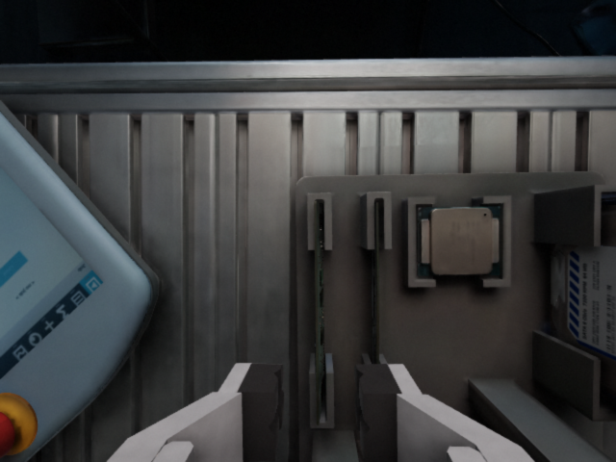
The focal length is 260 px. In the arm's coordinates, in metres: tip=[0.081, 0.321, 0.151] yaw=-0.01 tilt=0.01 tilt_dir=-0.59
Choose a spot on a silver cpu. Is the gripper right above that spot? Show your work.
Silver cpu: at (454, 236)
Spot straight below the gripper: (318, 309)
Error right in the picture ≈ 0.087 m
Error up in the picture ≈ 0.043 m
Picture right, in the arm's axes = (cos(yaw), sin(yaw)) = (cos(-0.01), sin(-0.01)) = (1.000, -0.010)
Picture up, in the arm's axes = (-sin(yaw), cos(yaw)) = (0.010, 1.000)
Move = error right * picture right + error up * picture up = 0.087 * (1.000, -0.010) + 0.043 * (0.010, 1.000) = (0.087, 0.042) m
New position = tip + move = (0.081, 0.321) + (0.087, 0.042) = (0.168, 0.363) m
Length of the move = sqrt(0.087^2 + 0.042^2) = 0.097 m
Lined up (within 0.02 m)? 0.097 >= 0.02, so no
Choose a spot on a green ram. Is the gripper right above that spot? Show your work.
Green ram: at (317, 212)
Spot straight below the gripper: (318, 309)
Error right in the picture ≈ -0.001 m
Error up in the picture ≈ 0.059 m
Picture right, in the arm's axes = (cos(yaw), sin(yaw)) = (cos(-0.01), sin(-0.01)) = (1.000, -0.010)
Picture up, in the arm's axes = (-sin(yaw), cos(yaw)) = (0.010, 1.000)
Move = error right * picture right + error up * picture up = -0.001 * (1.000, -0.010) + 0.059 * (0.010, 1.000) = (0.000, 0.059) m
New position = tip + move = (0.081, 0.321) + (0.000, 0.059) = (0.081, 0.380) m
Length of the move = sqrt(0.000^2 + 0.059^2) = 0.059 m
Lined up (within 0.02 m)? 0.059 >= 0.02, so no
